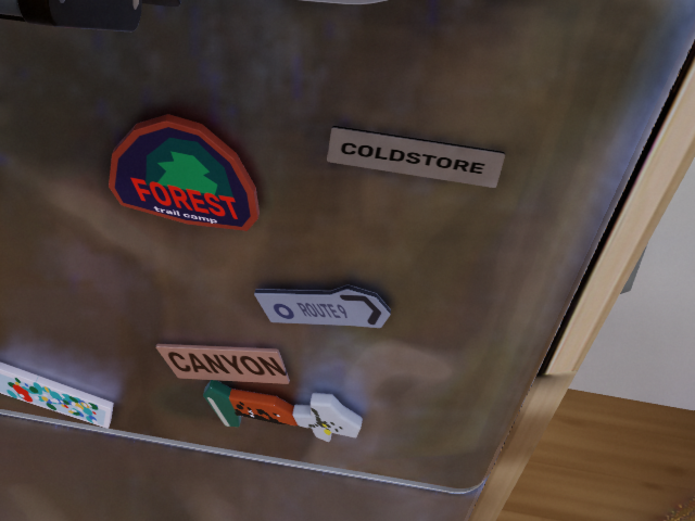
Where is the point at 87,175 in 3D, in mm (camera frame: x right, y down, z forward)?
(-135, -44, 452)

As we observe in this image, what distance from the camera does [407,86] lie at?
368 mm

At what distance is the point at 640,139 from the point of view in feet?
1.257

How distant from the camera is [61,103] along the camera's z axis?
41.1cm

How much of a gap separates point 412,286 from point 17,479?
560 mm

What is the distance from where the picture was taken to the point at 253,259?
489mm

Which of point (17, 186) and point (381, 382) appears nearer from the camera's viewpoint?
point (17, 186)

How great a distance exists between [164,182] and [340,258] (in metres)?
0.103

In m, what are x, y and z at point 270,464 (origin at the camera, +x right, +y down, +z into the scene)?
(-0.064, 0.169, 0.725)

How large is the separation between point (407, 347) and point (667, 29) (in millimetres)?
268

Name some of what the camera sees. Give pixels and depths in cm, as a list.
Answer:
- colourful picture magnet (19, 383): 66.0 cm
- grey sign magnet (341, 301): 50.0 cm
- orange rectangular magnet (226, 363): 58.4 cm

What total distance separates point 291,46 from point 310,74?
0.053 ft

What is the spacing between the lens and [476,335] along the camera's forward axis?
51.6 centimetres

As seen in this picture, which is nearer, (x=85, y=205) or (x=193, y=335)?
(x=85, y=205)

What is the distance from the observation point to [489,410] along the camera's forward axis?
58.9cm

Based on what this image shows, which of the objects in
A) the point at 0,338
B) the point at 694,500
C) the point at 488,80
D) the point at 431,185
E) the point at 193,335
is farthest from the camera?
the point at 694,500

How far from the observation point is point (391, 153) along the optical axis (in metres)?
0.400

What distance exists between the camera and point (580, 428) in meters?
2.041
